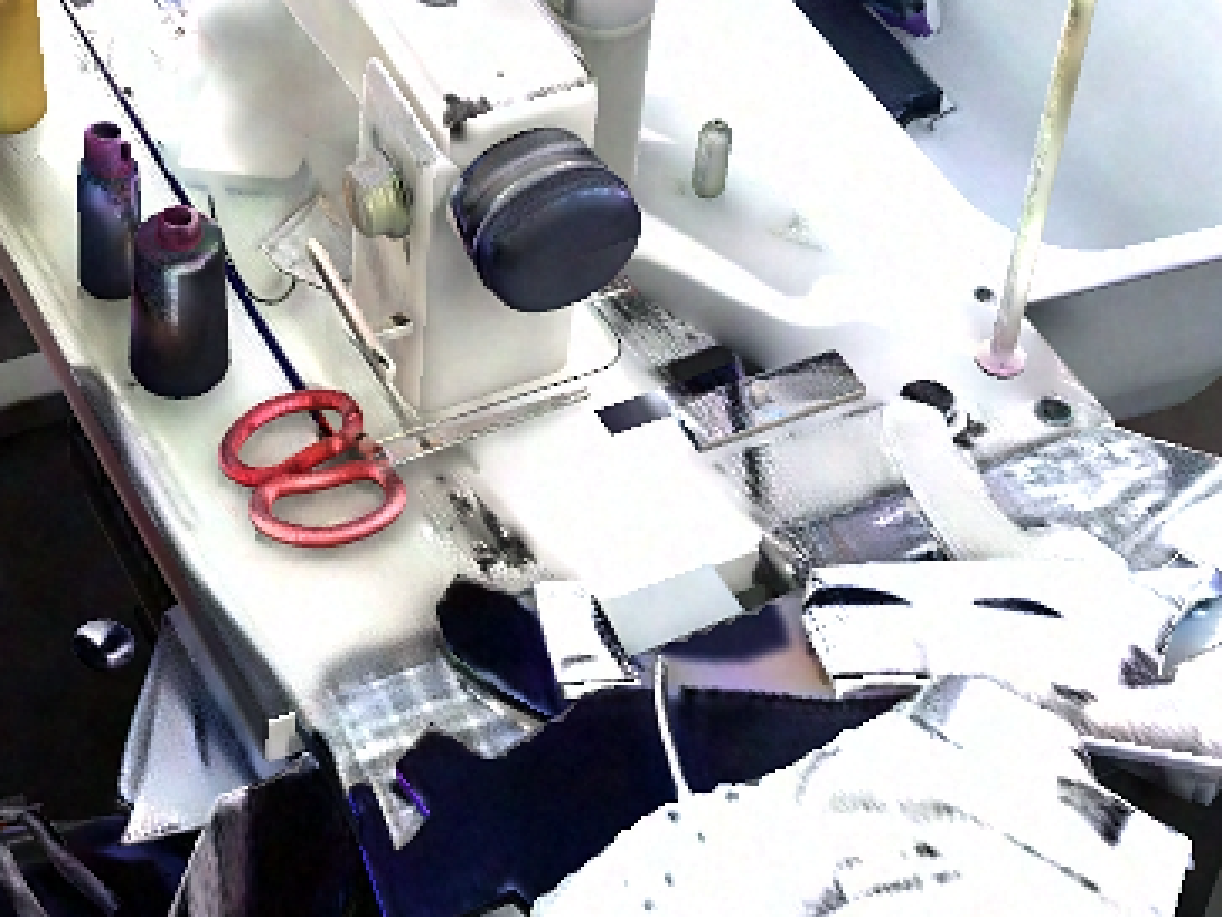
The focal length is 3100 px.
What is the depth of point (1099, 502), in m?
1.62
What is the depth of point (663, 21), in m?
1.90
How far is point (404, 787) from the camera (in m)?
1.45
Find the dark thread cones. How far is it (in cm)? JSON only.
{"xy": [176, 297], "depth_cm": 158.6}
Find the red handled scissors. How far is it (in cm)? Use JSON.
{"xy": [273, 478], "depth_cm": 158.2}
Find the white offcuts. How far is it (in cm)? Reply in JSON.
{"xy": [760, 891], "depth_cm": 138.5}
